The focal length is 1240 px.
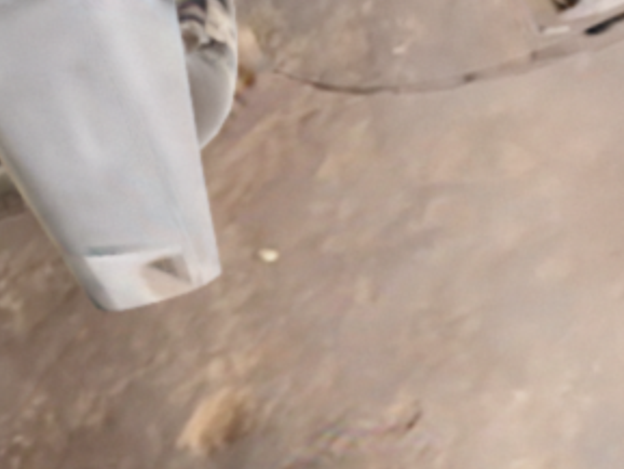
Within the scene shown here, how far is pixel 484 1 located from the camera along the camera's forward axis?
3.652 ft

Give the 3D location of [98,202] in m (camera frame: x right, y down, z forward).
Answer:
(-0.103, -0.016, 0.597)

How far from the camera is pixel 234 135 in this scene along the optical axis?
3.662ft

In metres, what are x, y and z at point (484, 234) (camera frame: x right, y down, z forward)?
(0.149, 0.000, 1.078)

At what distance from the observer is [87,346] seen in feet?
3.600

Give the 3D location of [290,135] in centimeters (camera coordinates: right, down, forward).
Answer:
(-1.9, -8.9, 111.1)

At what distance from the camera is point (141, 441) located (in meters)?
1.078

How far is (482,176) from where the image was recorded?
1.087 meters

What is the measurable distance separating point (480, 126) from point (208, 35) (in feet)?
0.901

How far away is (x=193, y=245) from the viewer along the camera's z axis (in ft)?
2.040

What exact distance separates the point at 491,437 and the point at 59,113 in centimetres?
59.6

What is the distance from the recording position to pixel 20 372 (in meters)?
1.100

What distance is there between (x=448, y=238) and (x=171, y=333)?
256 millimetres

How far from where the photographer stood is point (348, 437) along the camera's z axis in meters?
1.061

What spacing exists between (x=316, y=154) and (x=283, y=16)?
5.22 inches

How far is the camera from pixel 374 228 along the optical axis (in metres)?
1.089

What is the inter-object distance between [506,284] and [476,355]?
0.066 m
